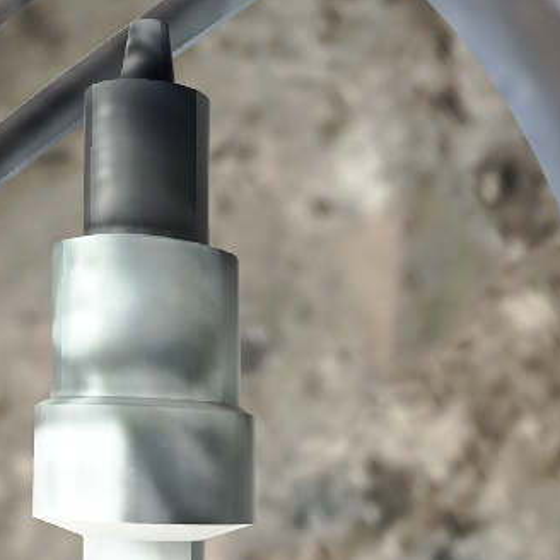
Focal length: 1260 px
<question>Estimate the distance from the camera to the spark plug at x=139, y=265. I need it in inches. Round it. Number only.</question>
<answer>5</answer>
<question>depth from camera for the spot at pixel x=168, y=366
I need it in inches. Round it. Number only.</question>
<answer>4</answer>
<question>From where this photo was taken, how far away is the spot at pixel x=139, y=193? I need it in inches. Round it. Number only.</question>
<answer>5</answer>
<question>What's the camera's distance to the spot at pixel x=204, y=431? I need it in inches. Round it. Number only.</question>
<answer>4</answer>
